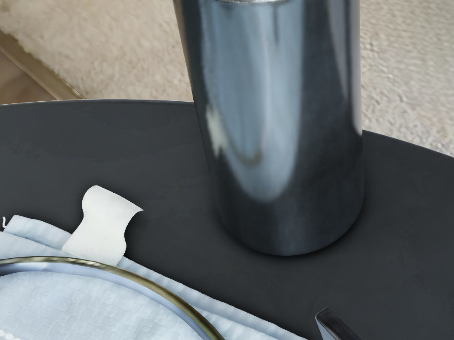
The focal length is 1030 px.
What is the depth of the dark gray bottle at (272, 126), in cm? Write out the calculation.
Real size ~ 8.2 cm
Edges: (199, 128), (361, 125)
Apparent size = sqrt((361 - 199)**2 + (128 - 125)**2) = 162 px
Distance = focal length * real size / apparent size = 1030 * 8.2 / 162 = 52.1 cm
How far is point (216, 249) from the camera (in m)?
0.578
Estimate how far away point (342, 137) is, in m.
0.510
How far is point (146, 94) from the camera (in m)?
1.667
